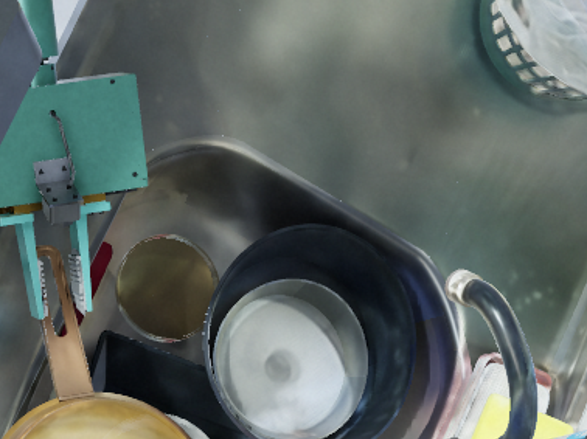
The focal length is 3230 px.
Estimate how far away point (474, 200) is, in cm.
275.7
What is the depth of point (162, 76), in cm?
267.0
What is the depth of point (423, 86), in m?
2.755
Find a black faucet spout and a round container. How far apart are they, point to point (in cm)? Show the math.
Black faucet spout: at (472, 292), depth ≈ 234.3 cm
Round container: at (286, 328), depth ≈ 275.2 cm
Offset across the image ≈ 13.3 cm
Depth offset = 275.2 − 234.3 = 40.9 cm
Distance = √(offset across the image² + depth offset²) = √(13.3² + 40.9²) = 43.0 cm
